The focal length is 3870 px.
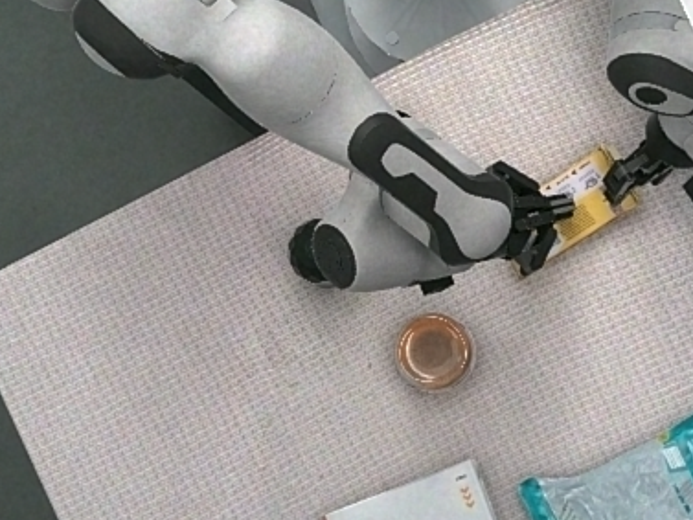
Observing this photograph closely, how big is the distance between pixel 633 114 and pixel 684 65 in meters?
0.362

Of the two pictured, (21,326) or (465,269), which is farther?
(21,326)

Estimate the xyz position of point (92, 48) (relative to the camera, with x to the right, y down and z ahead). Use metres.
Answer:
(-0.237, -0.197, 3.615)

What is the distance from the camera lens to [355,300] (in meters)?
4.206

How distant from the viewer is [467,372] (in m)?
4.127

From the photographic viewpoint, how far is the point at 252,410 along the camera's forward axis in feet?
13.812

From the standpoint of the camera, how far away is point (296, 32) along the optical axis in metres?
3.621

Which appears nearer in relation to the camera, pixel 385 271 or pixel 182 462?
pixel 385 271

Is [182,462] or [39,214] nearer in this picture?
[182,462]

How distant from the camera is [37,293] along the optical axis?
4263mm

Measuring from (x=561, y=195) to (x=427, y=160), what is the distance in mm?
403

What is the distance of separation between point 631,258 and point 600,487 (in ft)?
0.830

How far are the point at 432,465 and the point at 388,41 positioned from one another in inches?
26.26

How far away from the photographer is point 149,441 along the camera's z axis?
13.858 feet

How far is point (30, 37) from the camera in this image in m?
5.006

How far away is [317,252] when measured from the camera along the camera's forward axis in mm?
3914

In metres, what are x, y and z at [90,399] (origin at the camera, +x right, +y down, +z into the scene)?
(-0.279, 0.153, 4.240)
